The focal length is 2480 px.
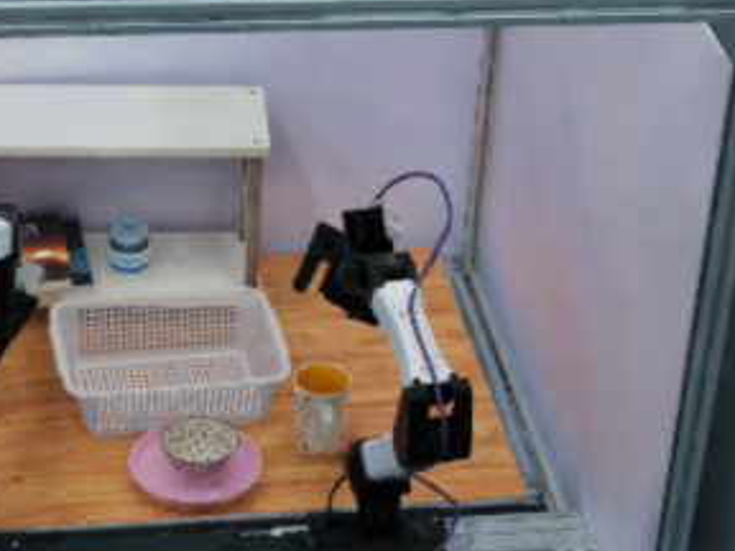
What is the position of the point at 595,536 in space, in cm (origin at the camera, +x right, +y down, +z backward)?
(33.5, 38.3, -364.3)

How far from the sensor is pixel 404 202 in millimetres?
4278

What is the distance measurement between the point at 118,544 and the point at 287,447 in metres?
0.35

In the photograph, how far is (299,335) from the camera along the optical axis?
4060mm

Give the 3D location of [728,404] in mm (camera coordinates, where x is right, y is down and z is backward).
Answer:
(500, 178, -3441)

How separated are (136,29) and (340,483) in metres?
1.03

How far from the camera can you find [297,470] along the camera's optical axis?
375.5cm

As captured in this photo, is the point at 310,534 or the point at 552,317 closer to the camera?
the point at 310,534

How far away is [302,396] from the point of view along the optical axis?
3733mm

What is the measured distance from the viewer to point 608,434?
355.2 centimetres

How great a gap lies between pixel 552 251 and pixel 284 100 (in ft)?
1.92

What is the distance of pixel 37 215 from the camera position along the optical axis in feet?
13.59

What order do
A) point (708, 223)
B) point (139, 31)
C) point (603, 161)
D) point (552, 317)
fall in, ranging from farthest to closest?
1. point (552, 317)
2. point (603, 161)
3. point (708, 223)
4. point (139, 31)

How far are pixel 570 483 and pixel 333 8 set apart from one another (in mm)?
1189

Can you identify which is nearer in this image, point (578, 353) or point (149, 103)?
point (578, 353)

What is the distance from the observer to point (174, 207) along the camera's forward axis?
4202mm

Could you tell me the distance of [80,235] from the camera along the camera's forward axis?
413.0 centimetres
